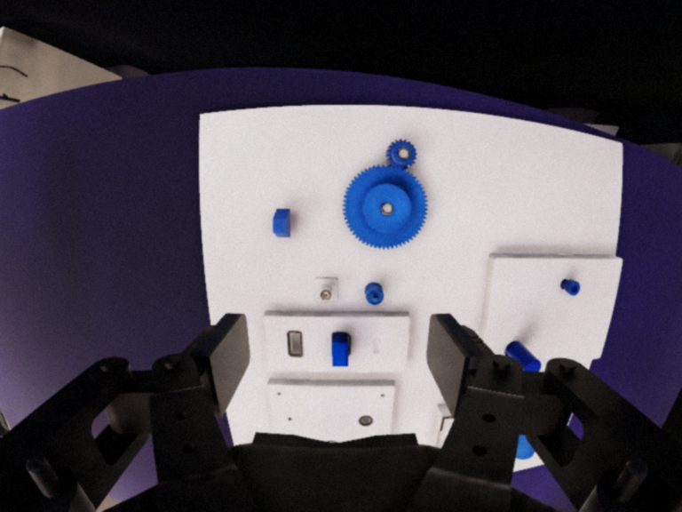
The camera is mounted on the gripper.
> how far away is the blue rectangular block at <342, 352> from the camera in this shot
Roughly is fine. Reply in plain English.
Maybe 24 cm.
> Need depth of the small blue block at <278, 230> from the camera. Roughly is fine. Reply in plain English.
Somewhere near 22 cm.
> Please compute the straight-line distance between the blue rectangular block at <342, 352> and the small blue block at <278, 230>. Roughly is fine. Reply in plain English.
About 10 cm apart.
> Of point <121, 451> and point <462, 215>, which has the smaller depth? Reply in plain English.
Point <121, 451>, by the look of it.
